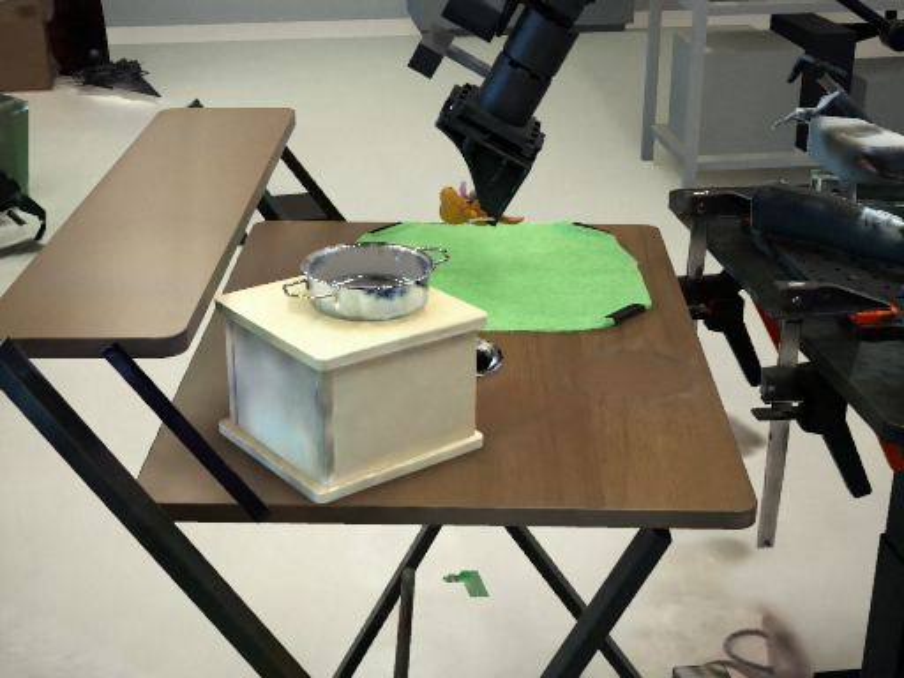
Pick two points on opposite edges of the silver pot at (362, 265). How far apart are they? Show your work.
Physical size ~ 10.2 cm
Opposite edges: (288, 282), (429, 282)
Size in pixels = 429 - 288 = 141 px
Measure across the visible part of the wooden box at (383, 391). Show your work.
Physical size ~ 18.6 cm
Opposite edges: (229, 385), (474, 396)
Size in pixels = sqrt((474 - 229)**2 + (396 - 385)**2) = 245 px
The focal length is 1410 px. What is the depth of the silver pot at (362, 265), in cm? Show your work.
Distance from the camera = focal length * physical size / size in pixels = 1410 * 10.2 / 141 = 102.0 cm
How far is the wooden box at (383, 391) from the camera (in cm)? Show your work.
Distance from the camera = focal length * physical size / size in pixels = 1410 * 18.6 / 245 = 107.0 cm
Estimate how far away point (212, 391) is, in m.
1.165
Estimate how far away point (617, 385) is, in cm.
117.7
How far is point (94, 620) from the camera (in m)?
2.083
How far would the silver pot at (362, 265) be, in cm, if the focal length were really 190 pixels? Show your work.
Distance from the camera = focal length * physical size / size in pixels = 190 * 10.2 / 141 = 13.7 cm
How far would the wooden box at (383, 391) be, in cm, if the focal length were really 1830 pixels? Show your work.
Distance from the camera = focal length * physical size / size in pixels = 1830 * 18.6 / 245 = 138.9 cm
